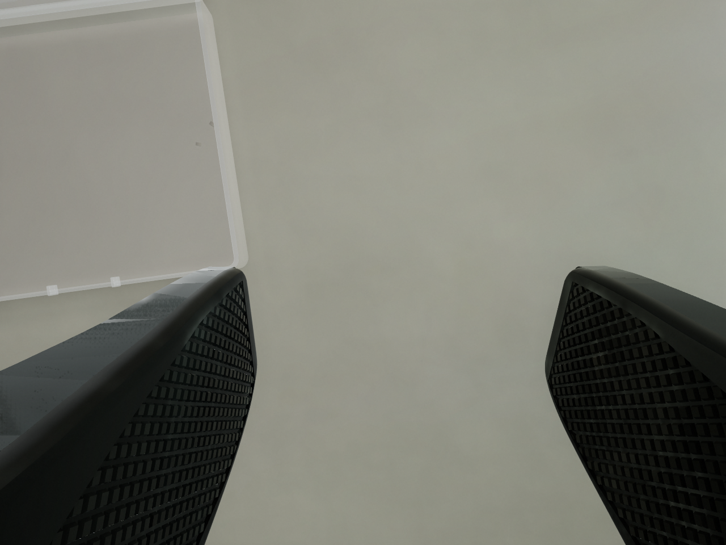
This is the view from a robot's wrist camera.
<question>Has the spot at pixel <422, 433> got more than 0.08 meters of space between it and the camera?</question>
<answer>yes</answer>
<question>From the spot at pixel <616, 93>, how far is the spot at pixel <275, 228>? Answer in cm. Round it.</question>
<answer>14 centimeters</answer>
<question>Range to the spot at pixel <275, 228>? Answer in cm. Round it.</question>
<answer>16 centimeters</answer>
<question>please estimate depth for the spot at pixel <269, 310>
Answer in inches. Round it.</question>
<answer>6 inches</answer>
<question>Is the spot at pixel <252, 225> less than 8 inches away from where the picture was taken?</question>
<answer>yes</answer>
